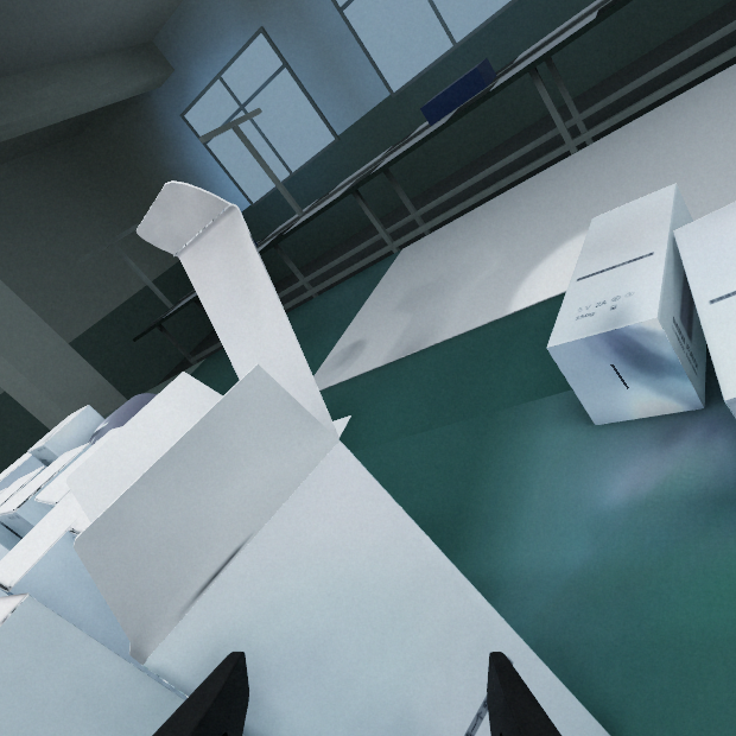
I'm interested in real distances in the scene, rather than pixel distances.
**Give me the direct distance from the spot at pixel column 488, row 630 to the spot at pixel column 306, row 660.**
65 mm.

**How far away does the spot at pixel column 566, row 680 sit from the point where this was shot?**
241 mm.

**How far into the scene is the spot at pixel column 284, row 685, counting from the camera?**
140 mm.

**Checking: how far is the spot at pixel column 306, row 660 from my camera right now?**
144 mm.

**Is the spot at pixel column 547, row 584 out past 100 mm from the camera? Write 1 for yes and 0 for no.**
1

